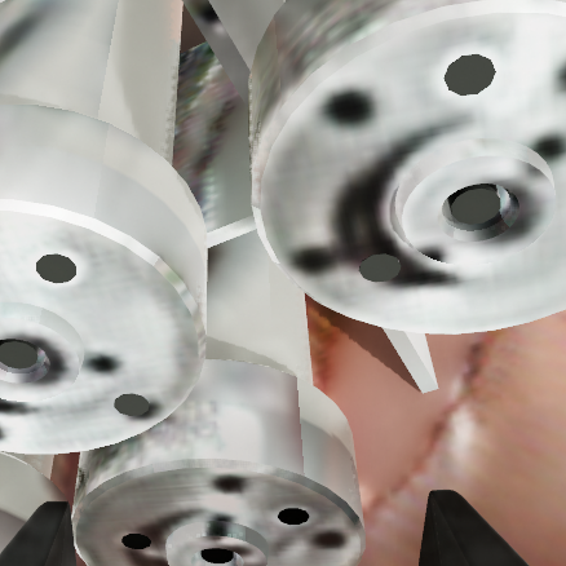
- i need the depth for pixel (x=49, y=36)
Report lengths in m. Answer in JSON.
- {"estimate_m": 0.103}
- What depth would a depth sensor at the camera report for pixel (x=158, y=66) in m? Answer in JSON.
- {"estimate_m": 0.111}
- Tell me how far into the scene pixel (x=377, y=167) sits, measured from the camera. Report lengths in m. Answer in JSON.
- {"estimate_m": 0.072}
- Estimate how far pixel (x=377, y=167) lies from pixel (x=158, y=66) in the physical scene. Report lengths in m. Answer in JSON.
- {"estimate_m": 0.048}
